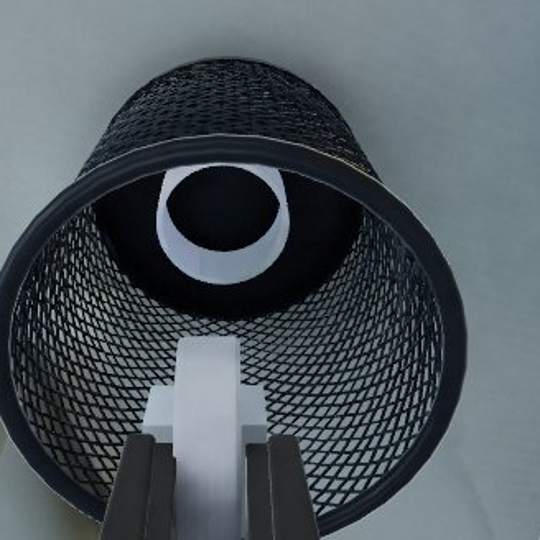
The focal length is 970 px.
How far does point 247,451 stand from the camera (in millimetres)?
129

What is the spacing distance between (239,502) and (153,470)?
0.01 m

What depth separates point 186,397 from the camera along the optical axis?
131 millimetres

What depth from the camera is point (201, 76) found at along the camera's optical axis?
23.4cm

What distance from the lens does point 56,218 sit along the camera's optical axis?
16.7 cm

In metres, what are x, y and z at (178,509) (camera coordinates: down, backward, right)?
(0.032, -0.127, -0.012)

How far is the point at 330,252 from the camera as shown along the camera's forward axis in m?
0.28

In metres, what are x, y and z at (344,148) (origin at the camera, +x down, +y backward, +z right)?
(-0.024, -0.202, 0.015)

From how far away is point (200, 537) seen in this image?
0.13m

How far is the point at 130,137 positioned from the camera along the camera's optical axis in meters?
0.20

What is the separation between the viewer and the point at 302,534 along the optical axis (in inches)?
4.46
